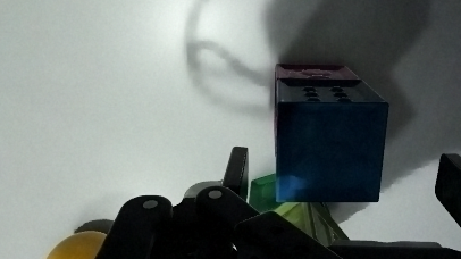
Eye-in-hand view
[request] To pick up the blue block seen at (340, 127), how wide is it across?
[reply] From the image, the width of the blue block seen at (340, 127) is estimated at 5.3 cm.
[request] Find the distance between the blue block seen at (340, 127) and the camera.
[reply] From the lens, the blue block seen at (340, 127) is about 17.3 cm away.
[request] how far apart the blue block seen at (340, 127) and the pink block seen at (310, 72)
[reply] The distance of the blue block seen at (340, 127) from the pink block seen at (310, 72) is about 8.2 cm.
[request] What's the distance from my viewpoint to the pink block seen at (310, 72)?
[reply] The camera sees the pink block seen at (310, 72) at a depth of 24.7 cm.
